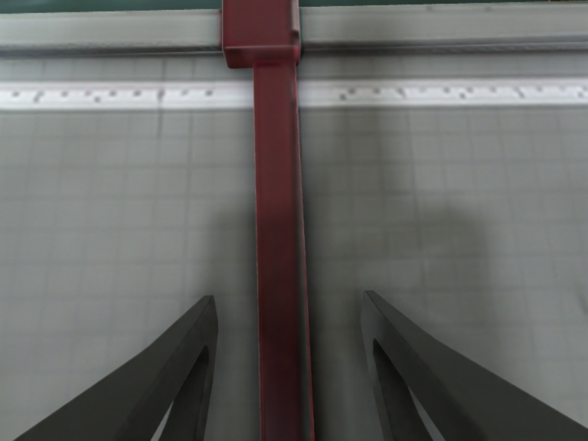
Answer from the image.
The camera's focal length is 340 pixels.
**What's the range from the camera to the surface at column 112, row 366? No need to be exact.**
Approx. 0.12 m.

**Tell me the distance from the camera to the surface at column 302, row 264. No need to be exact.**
Approx. 0.12 m.

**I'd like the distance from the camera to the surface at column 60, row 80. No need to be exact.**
Approx. 0.14 m.

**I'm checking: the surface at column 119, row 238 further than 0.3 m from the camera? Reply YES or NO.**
NO.

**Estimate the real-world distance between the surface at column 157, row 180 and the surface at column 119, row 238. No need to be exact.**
Approx. 0.03 m.

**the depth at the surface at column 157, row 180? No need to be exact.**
Approx. 0.13 m.

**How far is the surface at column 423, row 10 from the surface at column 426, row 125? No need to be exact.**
Approx. 0.05 m.

